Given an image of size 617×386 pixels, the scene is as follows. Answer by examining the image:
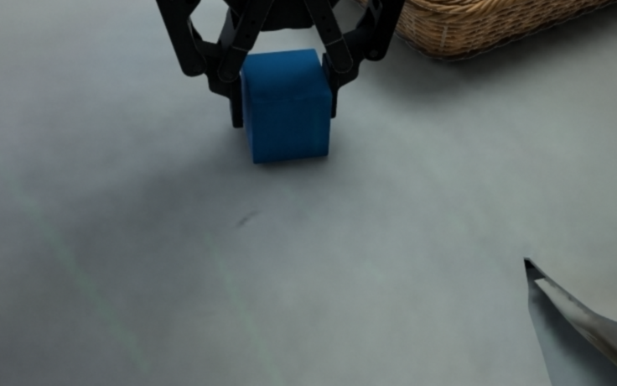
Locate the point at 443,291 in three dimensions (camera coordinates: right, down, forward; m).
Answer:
(0.073, 0.053, 0.397)

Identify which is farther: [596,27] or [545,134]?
[596,27]

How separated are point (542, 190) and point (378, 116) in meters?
0.12

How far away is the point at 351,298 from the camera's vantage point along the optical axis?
392 mm

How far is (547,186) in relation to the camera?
0.46m

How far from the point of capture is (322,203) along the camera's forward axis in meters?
0.44

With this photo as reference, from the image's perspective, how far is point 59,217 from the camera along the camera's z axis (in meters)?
0.43

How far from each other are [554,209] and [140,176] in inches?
9.99

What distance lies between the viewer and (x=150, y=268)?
402 millimetres

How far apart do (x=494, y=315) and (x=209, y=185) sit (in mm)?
184

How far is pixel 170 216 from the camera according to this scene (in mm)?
430

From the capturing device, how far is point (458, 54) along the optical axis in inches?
21.48

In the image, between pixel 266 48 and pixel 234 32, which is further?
pixel 266 48

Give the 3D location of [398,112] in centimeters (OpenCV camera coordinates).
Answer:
(6.2, -5.6, 50.6)

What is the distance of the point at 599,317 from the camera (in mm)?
365

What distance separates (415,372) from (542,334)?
7.7cm

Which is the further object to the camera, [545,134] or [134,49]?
[134,49]
